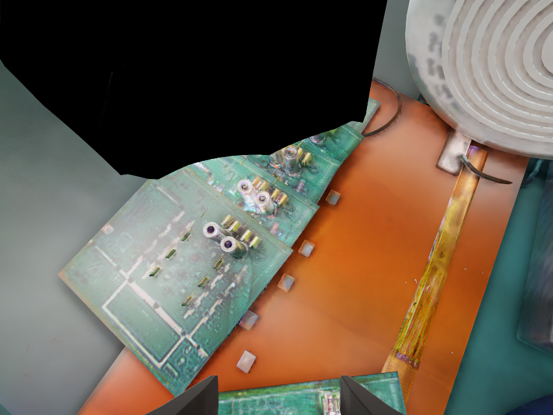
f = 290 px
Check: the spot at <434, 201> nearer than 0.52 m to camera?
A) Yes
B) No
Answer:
A
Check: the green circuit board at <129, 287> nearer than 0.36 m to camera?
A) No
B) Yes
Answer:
B
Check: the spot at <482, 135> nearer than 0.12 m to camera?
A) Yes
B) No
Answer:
B
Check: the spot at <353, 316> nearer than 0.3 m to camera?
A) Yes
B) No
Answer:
A
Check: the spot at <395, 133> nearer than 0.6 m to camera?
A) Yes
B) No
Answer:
A
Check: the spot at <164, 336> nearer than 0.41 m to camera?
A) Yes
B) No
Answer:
A
